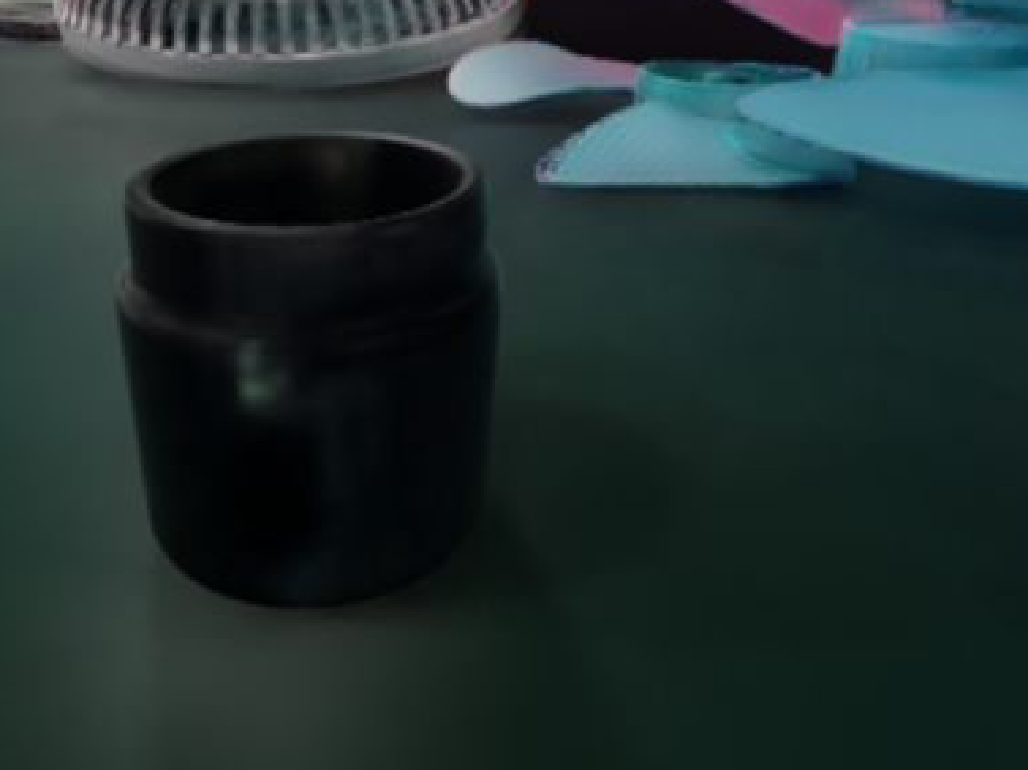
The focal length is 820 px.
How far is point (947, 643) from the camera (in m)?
0.073
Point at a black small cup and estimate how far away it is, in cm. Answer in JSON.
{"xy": [324, 455], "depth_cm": 6.8}
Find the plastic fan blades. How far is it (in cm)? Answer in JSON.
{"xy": [667, 145], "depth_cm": 21.4}
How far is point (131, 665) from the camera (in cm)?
7.1
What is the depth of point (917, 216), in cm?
18.2
